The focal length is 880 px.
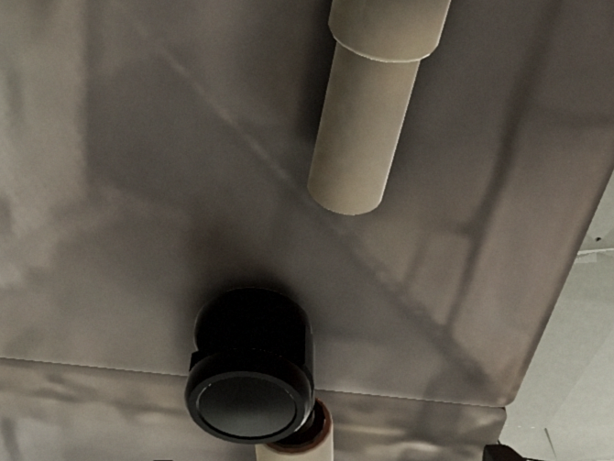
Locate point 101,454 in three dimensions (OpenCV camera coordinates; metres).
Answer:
(-0.060, 0.065, 0.253)

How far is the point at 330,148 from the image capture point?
17.0 cm

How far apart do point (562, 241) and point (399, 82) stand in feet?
0.221

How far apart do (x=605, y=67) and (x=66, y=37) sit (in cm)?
10.7

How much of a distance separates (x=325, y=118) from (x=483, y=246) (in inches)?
2.27

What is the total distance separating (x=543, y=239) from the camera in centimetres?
20.3

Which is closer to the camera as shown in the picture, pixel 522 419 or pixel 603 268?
pixel 603 268

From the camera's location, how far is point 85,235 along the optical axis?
0.205m

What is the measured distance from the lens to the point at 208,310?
20.9cm

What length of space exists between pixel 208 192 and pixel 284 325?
0.038 m

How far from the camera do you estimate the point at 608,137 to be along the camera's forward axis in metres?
0.186

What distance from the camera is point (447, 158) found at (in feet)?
0.623

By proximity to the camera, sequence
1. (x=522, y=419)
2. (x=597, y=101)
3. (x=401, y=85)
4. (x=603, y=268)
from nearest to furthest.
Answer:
1. (x=401, y=85)
2. (x=597, y=101)
3. (x=603, y=268)
4. (x=522, y=419)

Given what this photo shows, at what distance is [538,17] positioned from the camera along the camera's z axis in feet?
0.556

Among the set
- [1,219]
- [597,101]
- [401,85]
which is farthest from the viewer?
[1,219]

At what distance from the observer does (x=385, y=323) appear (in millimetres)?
221

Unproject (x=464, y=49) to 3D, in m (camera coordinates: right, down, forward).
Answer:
(0.031, -0.036, 0.174)

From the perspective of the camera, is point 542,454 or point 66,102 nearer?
point 66,102

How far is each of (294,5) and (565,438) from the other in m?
0.492

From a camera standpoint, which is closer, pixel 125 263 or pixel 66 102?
pixel 66 102

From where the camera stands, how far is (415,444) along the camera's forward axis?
248mm

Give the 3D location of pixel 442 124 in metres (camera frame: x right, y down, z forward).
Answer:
(0.028, -0.022, 0.185)

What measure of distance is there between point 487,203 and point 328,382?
69mm
